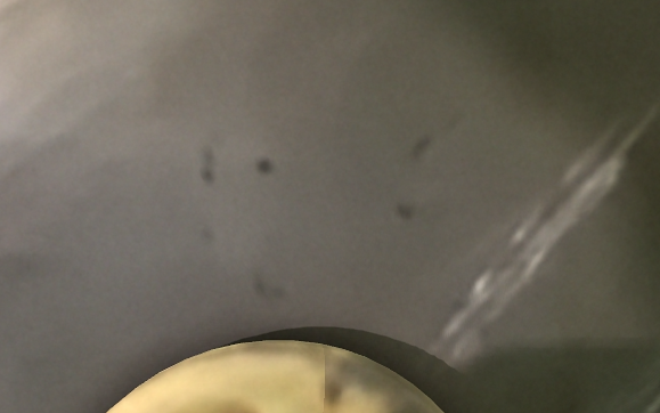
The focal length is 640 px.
> If you measured straight from pixel column 393, row 21 to pixel column 475, row 225 with a ruler, what would you get? Tell me briefly.
Straight line: 4.9 centimeters.
> Judge whether pixel column 226, row 59 lies more than 7 centimeters away from the camera.
yes
> Compute the norm of the vector from pixel column 522, row 185 to pixel column 278, row 268. Tell me briefly.
It comes to 5.8 centimeters.
> In the actual world, pixel column 357, row 334 is how far from pixel column 594, row 208? Tell me briefly.
My estimate is 6.3 centimeters.
